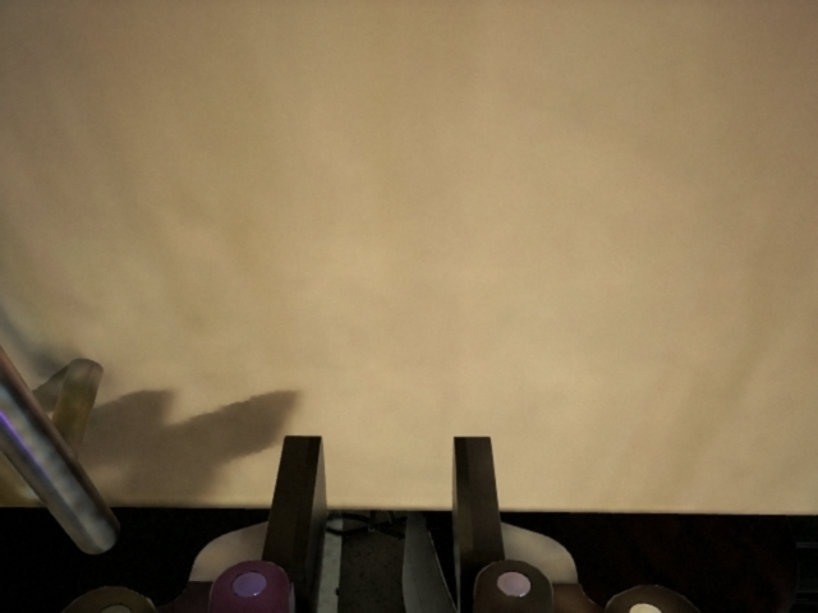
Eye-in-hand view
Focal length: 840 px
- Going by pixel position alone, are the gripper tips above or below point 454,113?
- Below.
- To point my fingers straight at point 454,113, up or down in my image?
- Up.
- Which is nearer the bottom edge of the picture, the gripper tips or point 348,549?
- Point 348,549.
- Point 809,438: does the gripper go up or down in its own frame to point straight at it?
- Down.
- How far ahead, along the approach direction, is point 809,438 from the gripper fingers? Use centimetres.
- Roughly 6.5 cm.
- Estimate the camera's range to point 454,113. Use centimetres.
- Roughly 15.5 cm.
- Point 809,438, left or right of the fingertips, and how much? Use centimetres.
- 12.2 cm right.
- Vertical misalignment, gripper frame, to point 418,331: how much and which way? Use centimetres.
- 1.0 cm up.
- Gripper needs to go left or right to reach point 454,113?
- Right.
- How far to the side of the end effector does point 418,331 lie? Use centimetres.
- 0.6 cm right.
